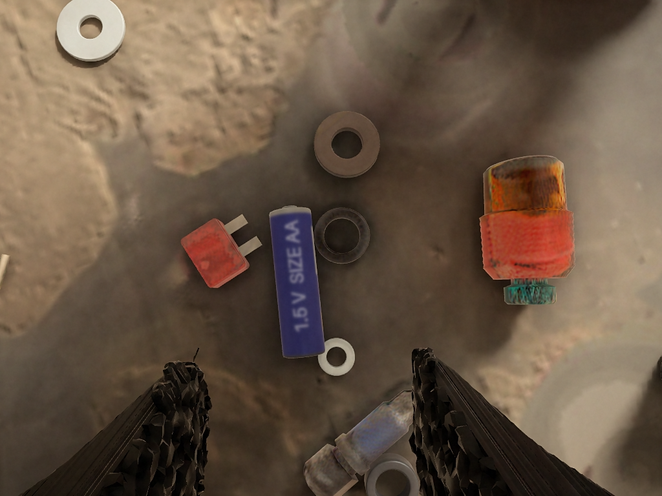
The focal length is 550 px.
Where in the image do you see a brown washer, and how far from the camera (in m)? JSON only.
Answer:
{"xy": [360, 128], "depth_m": 0.202}

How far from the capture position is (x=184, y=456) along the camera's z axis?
0.089m

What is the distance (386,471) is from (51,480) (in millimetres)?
152

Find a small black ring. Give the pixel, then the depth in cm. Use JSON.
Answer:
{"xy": [342, 258], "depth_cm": 19.8}

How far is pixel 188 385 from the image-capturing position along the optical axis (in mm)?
89

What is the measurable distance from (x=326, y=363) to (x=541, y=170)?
0.323 feet

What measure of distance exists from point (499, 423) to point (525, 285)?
0.389 feet

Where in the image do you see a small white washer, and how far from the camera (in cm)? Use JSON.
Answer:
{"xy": [332, 369], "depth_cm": 19.7}

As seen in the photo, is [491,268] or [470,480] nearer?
[470,480]

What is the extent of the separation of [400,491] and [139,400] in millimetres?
139

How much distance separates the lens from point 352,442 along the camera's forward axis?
185 millimetres

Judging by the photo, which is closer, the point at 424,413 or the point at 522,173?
the point at 424,413

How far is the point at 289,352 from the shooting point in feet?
0.613

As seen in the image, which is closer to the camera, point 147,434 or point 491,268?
point 147,434

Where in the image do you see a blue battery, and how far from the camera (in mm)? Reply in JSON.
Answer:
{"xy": [284, 232], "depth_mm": 189}

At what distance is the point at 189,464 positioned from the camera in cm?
8.9

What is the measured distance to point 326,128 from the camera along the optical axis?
0.663 feet

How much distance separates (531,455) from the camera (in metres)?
0.063

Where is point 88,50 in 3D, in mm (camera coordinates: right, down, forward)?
(-91, -75, 207)

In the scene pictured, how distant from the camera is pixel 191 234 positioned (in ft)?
0.631

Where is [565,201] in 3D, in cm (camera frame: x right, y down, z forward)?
(7.8, -1.6, 18.3)
